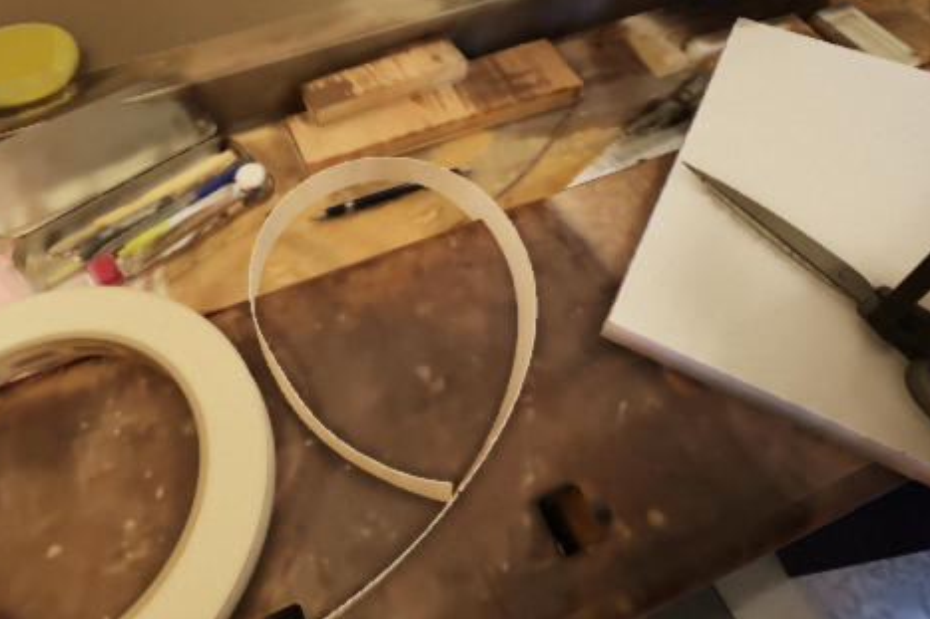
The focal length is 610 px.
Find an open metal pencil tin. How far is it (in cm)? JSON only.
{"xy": [102, 134], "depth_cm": 44.5}
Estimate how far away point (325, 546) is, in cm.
28.7
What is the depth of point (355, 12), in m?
0.500
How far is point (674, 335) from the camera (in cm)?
32.3
